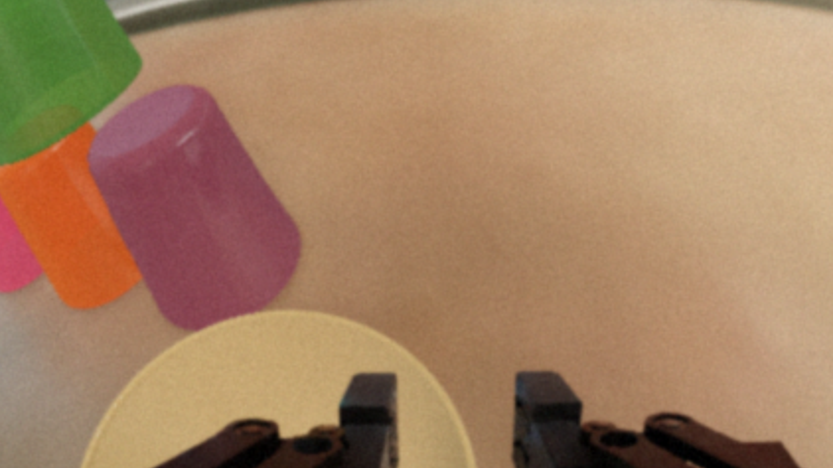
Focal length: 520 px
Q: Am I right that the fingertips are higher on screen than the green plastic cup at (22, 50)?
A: no
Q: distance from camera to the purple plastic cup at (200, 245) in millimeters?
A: ~185mm
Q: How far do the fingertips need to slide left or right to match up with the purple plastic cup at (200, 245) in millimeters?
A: left by 93mm
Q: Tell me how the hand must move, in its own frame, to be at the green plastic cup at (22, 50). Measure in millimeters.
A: left by 142mm, then up by 95mm, then forward by 43mm
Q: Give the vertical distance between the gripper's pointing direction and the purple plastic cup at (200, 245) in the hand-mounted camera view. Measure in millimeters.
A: up by 27mm
